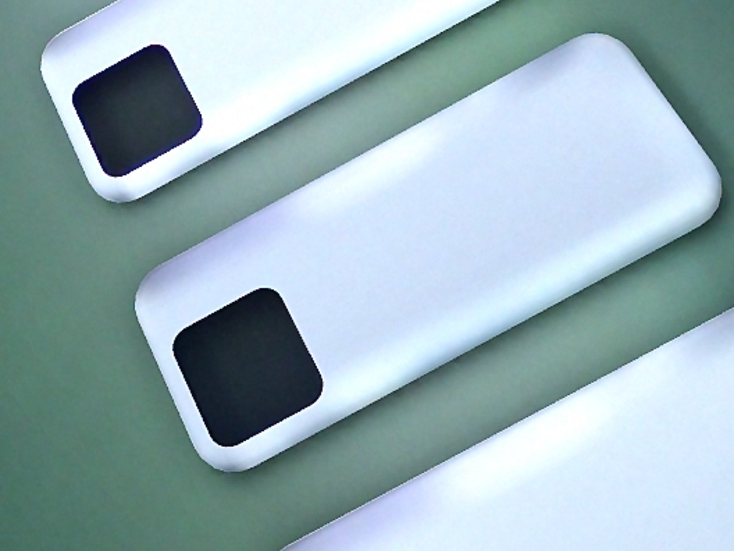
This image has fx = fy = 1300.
(1) Point x=307, y=324 and point x=180, y=477: distance, in millimeters? Number only.
Solution: 45
(2) From where this photo was taken, how far away is point x=20, y=263, in millimeters? Number only.
Solution: 319
(3) Using depth, how far is point x=159, y=381 from point x=20, y=263, in millimeters? Number only.
Solution: 51
(4) How much is the distance from point x=581, y=297 to point x=694, y=196, in millimeters? Number only.
Solution: 32
(5) If I'm looking through this camera, how far away is point x=225, y=512, in millimeters? Number only.
Solution: 283
